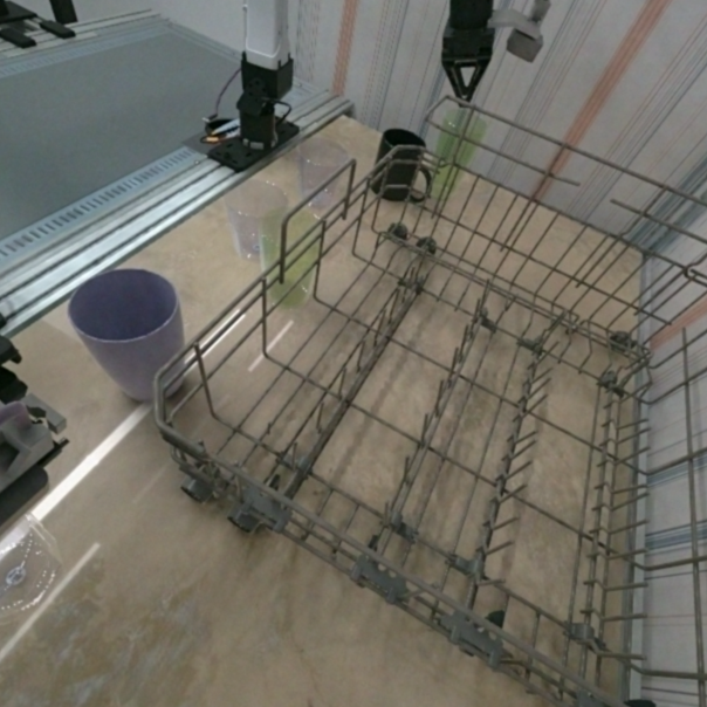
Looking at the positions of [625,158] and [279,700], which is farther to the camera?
[625,158]

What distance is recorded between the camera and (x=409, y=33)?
79.6cm

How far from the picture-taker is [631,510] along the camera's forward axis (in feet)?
1.649

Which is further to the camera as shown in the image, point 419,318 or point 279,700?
point 419,318

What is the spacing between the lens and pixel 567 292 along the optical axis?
0.690 metres

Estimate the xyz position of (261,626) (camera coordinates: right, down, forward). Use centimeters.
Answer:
(-7.7, 22.9, 35.6)

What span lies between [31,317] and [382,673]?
52.0cm

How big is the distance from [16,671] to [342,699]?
0.243 m

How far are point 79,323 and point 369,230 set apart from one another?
455mm

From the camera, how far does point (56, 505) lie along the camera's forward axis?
378mm

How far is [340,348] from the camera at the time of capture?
1.749 ft

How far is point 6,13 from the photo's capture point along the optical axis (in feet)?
2.775

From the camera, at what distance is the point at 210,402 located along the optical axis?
38.9cm

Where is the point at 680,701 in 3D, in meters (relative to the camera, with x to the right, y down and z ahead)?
(0.285, 0.301, 0.358)

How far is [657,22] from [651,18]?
12 mm

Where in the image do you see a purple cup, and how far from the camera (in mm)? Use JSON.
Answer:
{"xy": [136, 336], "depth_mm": 448}

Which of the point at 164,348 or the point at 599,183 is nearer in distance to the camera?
the point at 164,348

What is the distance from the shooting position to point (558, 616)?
0.402m
